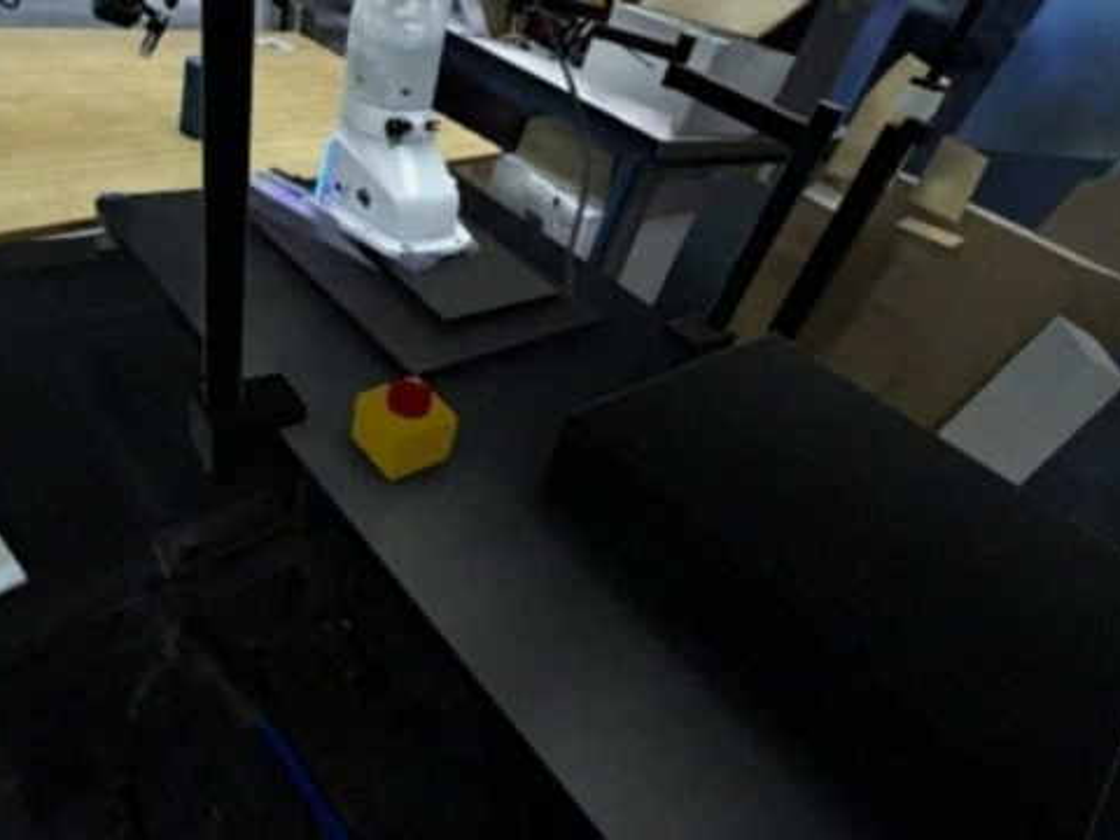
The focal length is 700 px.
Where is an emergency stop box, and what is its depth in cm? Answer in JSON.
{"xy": [423, 421], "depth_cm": 61.4}
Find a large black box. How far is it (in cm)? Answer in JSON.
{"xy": [1002, 635], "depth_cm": 51.2}
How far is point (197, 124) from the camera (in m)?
1.206
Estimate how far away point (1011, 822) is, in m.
0.416
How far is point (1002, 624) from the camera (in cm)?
52.1
